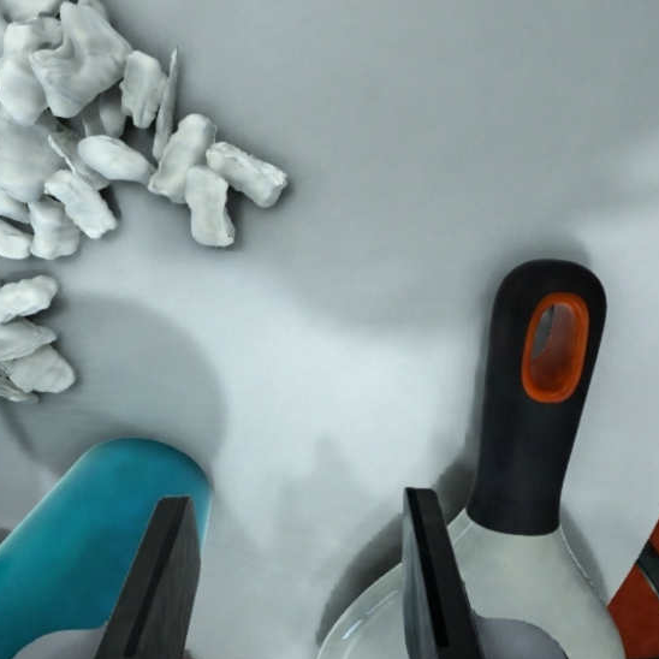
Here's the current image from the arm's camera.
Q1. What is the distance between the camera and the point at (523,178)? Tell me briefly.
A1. Its depth is about 18.2cm.

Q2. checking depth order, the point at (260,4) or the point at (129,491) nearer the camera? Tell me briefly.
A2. Should be the point at (260,4).

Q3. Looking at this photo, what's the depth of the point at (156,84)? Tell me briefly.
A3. I'd estimate 16.4cm.

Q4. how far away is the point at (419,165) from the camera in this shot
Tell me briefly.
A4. Depth: 18.1cm.

